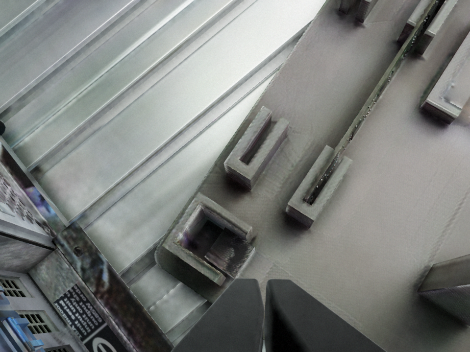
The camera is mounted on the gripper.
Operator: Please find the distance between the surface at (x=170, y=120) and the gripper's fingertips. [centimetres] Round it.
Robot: 23 centimetres
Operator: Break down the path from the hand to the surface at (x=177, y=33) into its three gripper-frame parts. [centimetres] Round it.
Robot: Left: 3 centimetres, up: 3 centimetres, forward: 26 centimetres
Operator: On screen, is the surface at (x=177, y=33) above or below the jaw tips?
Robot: Above
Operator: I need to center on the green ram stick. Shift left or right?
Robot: Right
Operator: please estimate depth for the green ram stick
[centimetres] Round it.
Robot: 29 centimetres
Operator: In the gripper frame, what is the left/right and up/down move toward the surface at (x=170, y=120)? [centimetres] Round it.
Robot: Left: 3 centimetres, down: 2 centimetres
